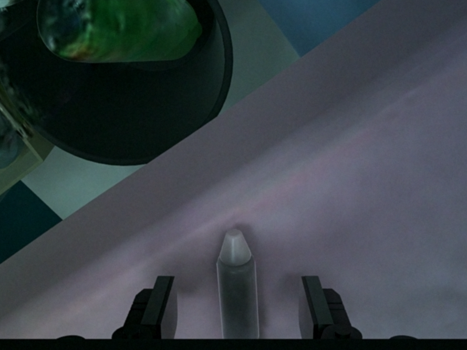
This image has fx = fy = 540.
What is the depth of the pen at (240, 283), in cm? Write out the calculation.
Actual size: about 1.5 cm
Edges: (218, 285), (256, 283)
Size in the image = sqrt((256 - 218)^2 + (285 - 283)^2) = 38 px
Distance = focal length * actual size / size in the image = 540 * 1.5 / 38 = 21.3 cm
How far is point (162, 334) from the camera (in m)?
0.174
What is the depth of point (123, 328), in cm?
16.8
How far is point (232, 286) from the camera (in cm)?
20.6
